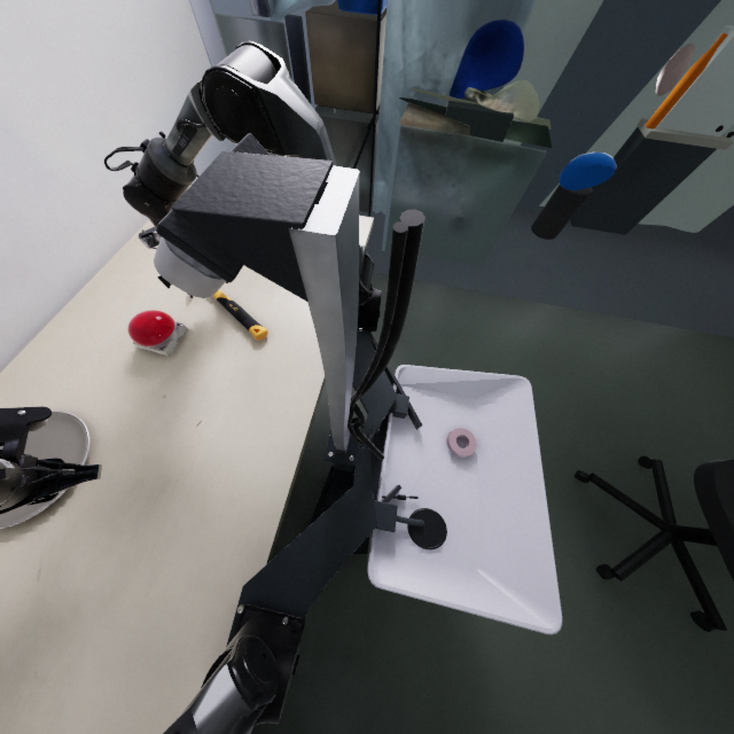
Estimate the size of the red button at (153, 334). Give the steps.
Real span ≈ 9.7 cm
Edge pixels: (144, 348), (167, 313)
Span in the image = √((167 − 144)² + (348 − 313)²) = 42 px
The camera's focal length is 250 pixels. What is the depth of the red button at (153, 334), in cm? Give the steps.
Distance from the camera = focal length × real span / span in the image = 250 × 9.7 / 42 = 57.7 cm
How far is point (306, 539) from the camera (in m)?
0.42
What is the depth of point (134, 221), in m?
0.75
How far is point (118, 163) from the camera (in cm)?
68.4
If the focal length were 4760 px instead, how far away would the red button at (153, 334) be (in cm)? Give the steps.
Distance from the camera = focal length × real span / span in the image = 4760 × 9.7 / 42 = 1099.3 cm
